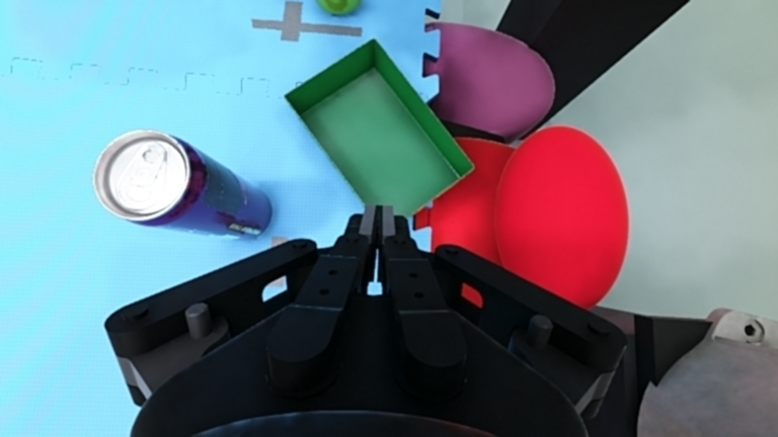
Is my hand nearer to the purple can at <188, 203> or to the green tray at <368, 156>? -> purple can
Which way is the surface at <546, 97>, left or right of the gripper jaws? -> right
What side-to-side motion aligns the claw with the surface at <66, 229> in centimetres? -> left 31.6
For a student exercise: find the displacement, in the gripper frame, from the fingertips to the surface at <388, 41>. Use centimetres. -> right 0.6, up 10.9, forward 26.5
